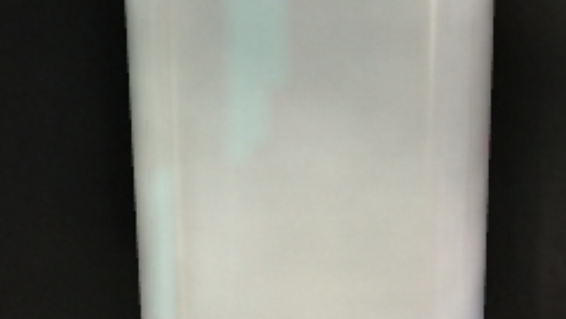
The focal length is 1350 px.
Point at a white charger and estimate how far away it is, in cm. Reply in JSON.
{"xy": [315, 109], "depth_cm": 13.7}
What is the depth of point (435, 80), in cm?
13.6
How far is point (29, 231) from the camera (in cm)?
16.7
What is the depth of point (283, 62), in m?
0.136
